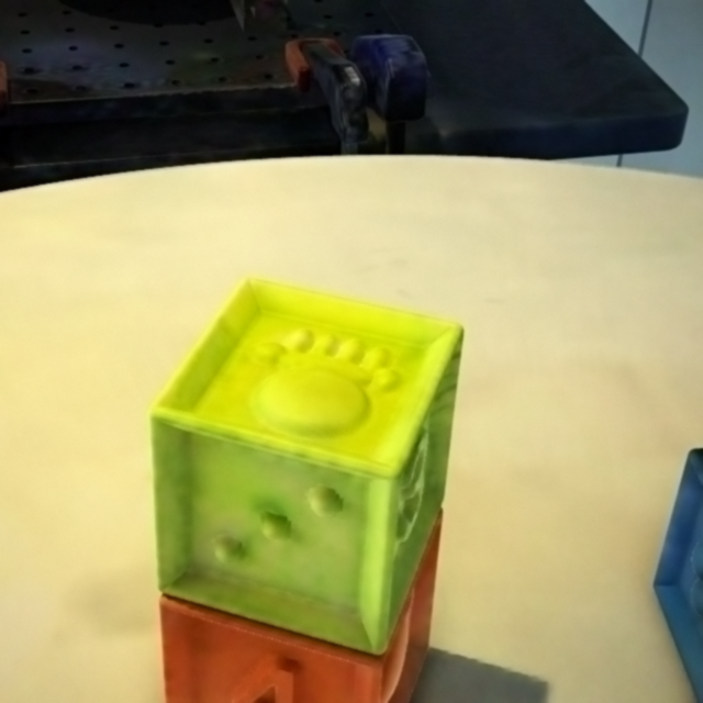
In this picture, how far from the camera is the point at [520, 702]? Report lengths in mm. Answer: 345 mm
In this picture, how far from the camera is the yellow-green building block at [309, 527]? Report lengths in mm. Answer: 275 mm
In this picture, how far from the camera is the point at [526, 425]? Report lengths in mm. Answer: 438 mm
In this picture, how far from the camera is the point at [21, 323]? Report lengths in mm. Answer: 472 mm
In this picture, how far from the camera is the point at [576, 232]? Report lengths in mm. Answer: 540 mm
